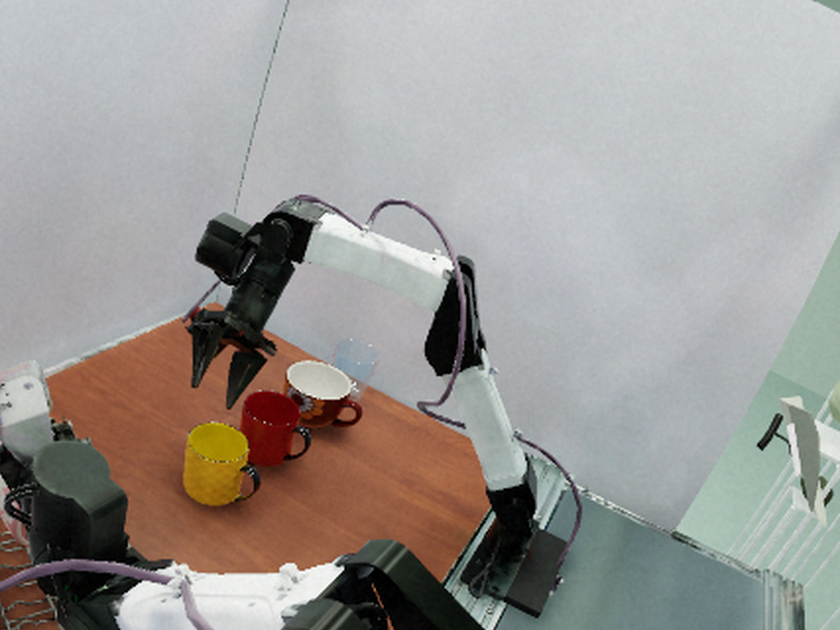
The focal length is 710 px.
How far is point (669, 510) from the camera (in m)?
1.225
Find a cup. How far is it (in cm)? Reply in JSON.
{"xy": [325, 384], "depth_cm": 121.1}
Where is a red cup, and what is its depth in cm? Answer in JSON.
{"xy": [280, 428], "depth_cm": 100.2}
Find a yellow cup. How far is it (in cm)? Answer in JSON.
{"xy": [229, 445], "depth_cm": 97.1}
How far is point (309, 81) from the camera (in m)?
1.263
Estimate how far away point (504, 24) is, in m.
1.099
